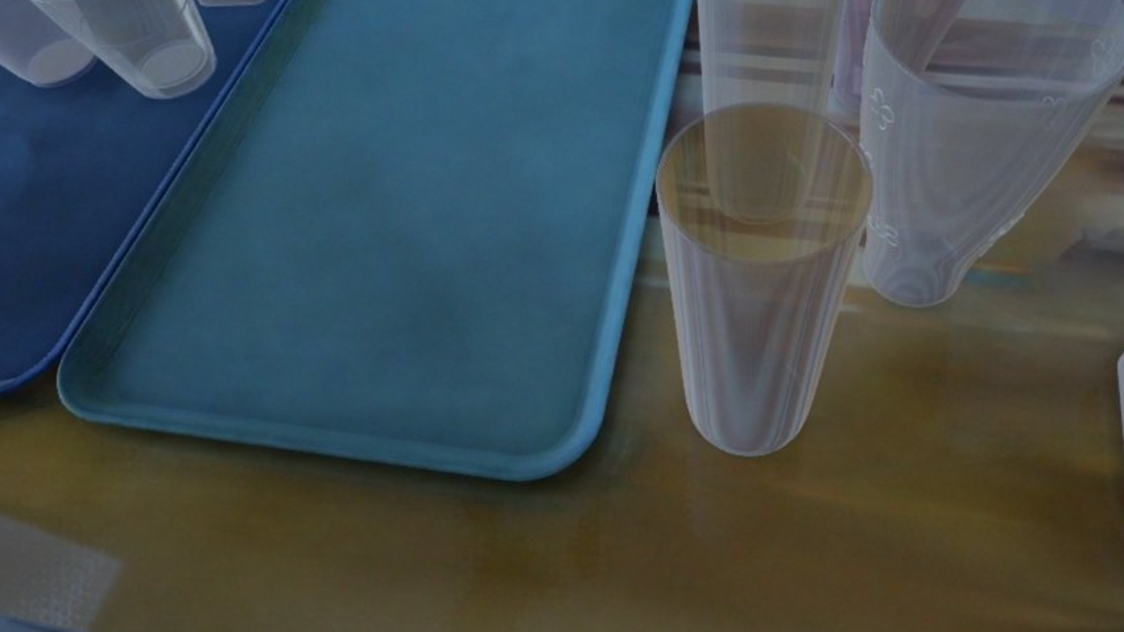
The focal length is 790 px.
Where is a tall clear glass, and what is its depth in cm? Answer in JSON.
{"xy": [1009, 99], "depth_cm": 32.2}
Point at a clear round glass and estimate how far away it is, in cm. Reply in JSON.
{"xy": [129, 9], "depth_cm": 42.2}
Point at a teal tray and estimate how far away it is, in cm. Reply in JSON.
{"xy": [442, 211], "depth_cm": 41.9}
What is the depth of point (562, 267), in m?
0.39
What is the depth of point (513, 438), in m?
0.35
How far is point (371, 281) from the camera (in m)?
0.40
